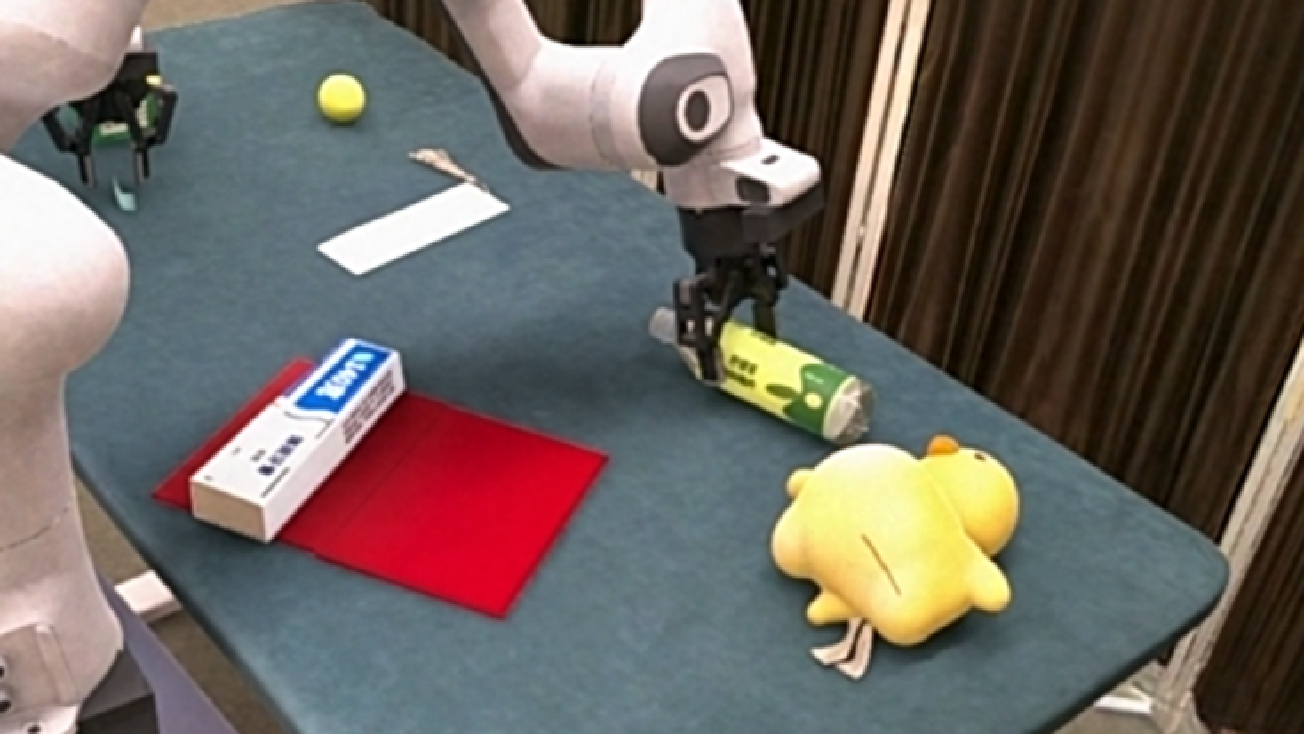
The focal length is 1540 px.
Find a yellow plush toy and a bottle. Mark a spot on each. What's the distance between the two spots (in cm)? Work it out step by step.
Yellow plush toy: pixel (892, 530), depth ≈ 112.2 cm
Bottle: pixel (841, 406), depth ≈ 131.8 cm
Gap across the image ≈ 9.1 cm
Depth gap = 131.8 - 112.2 = 19.6 cm
Straight-line distance = √(gap across the image² + depth gap²) = √(9.1² + 19.6²) = 21.6 cm
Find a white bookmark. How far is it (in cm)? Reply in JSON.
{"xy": [365, 244], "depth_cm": 154.9}
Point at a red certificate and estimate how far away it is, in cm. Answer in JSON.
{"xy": [409, 503], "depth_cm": 122.6}
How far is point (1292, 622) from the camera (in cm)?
180.4
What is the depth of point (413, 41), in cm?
197.0
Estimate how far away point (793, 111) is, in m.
2.139
